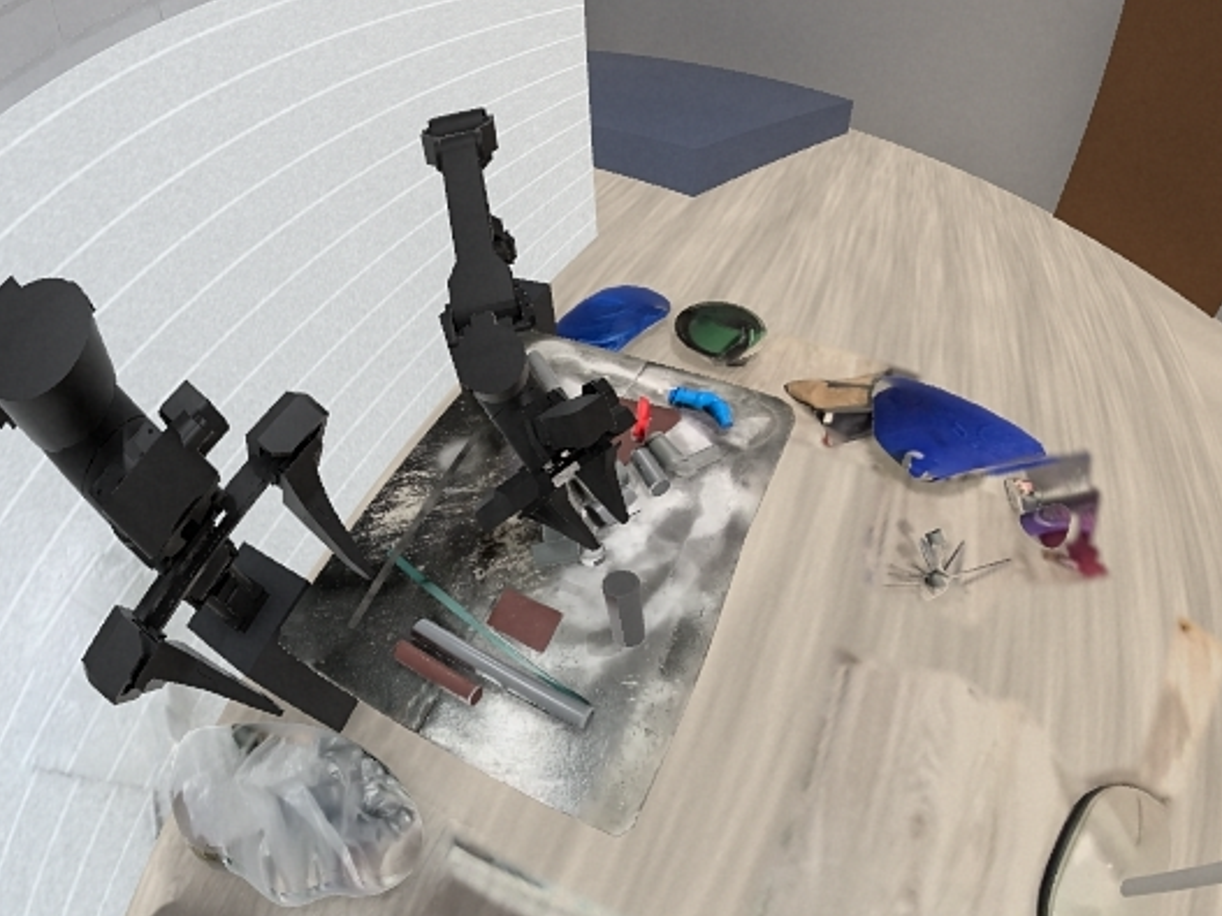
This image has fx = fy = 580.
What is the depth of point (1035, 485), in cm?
100.0
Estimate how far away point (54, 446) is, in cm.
15.7
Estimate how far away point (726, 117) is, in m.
1.736
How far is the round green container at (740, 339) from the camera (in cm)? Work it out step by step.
Actual size ≈ 18.9 cm
Edge pixels: (677, 333), (767, 333)
Size in pixels = 767 − 677 = 90 px
Depth = focal length × actual size ÷ size in pixels = 580 × 18.9 ÷ 90 = 121.8 cm
